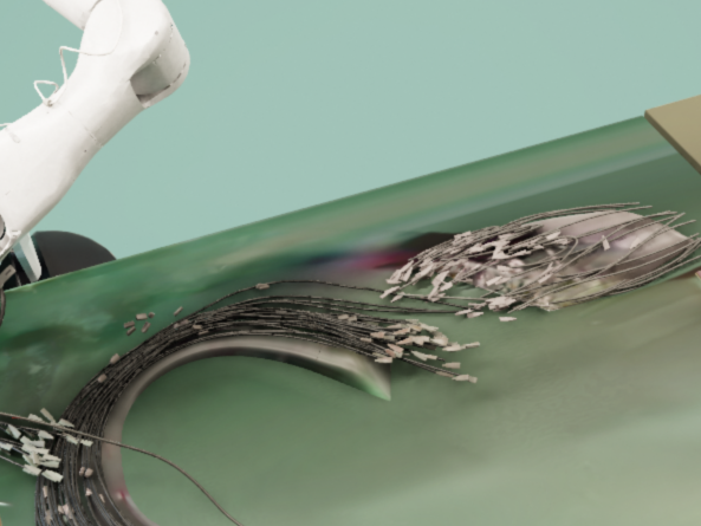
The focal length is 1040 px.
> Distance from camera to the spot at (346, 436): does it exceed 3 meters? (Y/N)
N.
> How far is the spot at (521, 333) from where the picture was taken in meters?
1.48 meters.
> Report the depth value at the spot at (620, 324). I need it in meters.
1.48 meters.
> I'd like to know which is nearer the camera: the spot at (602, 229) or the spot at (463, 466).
The spot at (463, 466).
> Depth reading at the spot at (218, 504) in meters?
1.29 meters.
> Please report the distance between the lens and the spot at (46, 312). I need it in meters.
1.56 meters.
